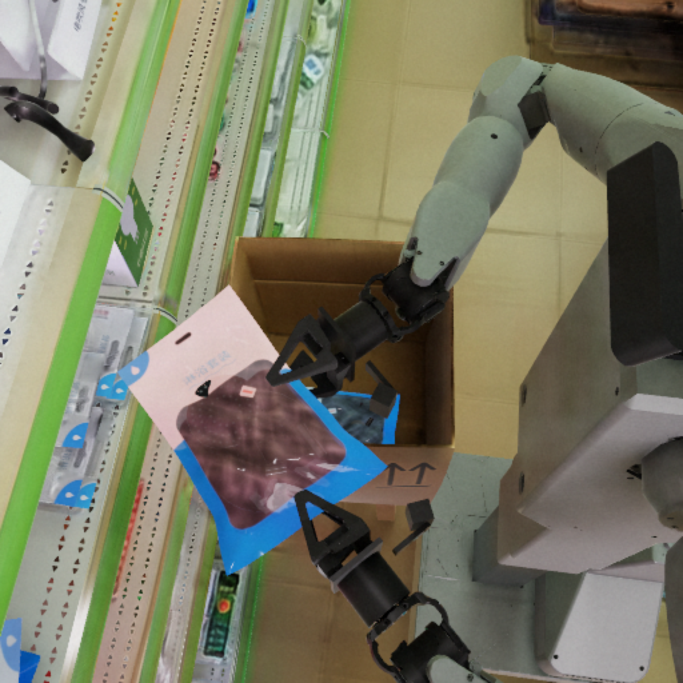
please estimate depth for the plastic packet at pixel (215, 360) -> That's 900 mm.
What depth does the camera see the point at (556, 670) at? -> Around 1612 mm.
I want to know how far the point at (666, 451) is from the camera. -> 677 mm, roughly.
Estimate how far from the lens the point at (400, 312) is. -> 924 mm or so.
closer to camera: the point at (344, 527) or the point at (522, 612)? -> I'd say the point at (344, 527).
